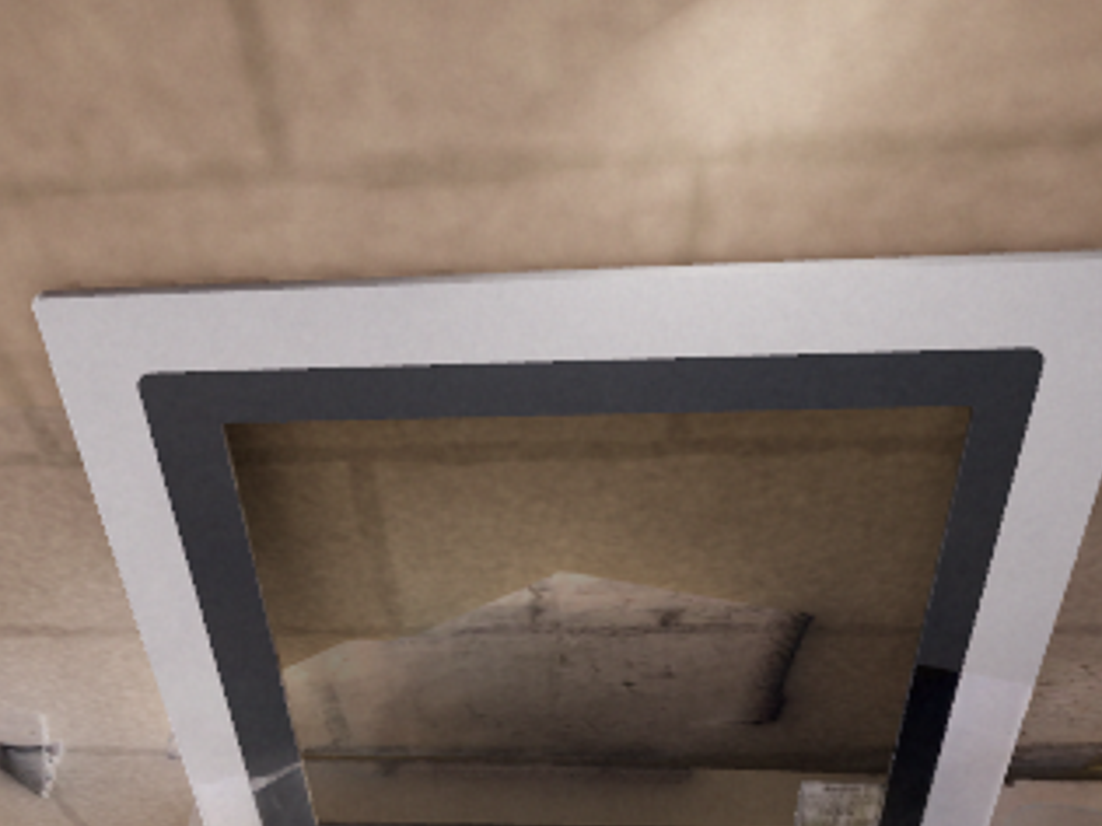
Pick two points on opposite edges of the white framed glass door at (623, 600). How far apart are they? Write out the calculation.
Actual span ≈ 60.3 cm
Opposite edges: (136, 619), (1066, 584)
Span in the image = √((1066 − 136)² + (619 − 584)²) = 931 px
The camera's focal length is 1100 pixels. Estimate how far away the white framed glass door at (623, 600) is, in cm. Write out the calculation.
Distance from the camera = focal length × actual span / span in the image = 1100 × 60.3 / 931 = 71.2 cm
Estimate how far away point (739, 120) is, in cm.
51.6
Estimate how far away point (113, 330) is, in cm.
62.5
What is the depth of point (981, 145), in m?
0.518
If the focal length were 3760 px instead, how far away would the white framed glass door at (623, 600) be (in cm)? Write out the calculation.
Distance from the camera = focal length × actual span / span in the image = 3760 × 60.3 / 931 = 243.5 cm
